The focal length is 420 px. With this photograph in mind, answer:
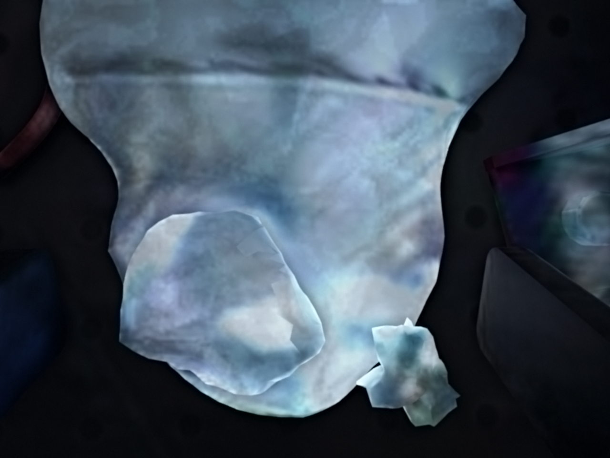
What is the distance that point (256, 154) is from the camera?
0.278ft

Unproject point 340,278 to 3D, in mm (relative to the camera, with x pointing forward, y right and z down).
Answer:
(86, 7, 10)

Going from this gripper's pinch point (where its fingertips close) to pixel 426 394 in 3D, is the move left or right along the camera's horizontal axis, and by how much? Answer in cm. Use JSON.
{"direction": "right", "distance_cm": 2.8}

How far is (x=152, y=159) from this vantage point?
8.8cm

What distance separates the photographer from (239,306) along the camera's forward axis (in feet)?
0.211

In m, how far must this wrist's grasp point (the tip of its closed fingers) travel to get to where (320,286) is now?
0.016

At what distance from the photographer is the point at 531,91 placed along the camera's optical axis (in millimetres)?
113

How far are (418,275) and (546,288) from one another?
32mm

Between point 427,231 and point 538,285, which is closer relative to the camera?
point 538,285

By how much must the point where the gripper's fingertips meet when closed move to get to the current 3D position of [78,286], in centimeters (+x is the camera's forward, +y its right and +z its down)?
(1.2, -5.2, 0.6)

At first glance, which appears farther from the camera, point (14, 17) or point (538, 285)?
point (14, 17)

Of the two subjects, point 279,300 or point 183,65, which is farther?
point 183,65

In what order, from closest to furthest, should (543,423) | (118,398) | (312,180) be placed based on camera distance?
1. (543,423)
2. (312,180)
3. (118,398)

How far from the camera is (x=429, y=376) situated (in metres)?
0.076

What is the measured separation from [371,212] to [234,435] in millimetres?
67

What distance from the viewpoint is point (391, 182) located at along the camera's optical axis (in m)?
0.092

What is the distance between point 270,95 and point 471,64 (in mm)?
51

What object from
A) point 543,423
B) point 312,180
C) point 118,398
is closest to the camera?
point 543,423

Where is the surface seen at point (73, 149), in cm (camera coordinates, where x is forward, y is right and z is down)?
(11.2, -6.2, -2.1)

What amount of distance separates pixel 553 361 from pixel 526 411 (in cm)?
1.3

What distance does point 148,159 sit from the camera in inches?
3.49

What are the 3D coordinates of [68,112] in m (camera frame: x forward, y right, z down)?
(0.096, -0.054, -0.027)

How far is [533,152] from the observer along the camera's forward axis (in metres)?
0.098

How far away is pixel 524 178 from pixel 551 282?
49 millimetres

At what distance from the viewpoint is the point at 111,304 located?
0.109m

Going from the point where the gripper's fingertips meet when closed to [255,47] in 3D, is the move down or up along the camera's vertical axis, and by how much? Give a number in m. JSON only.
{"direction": "up", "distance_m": 0.047}

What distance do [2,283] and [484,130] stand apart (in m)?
0.112
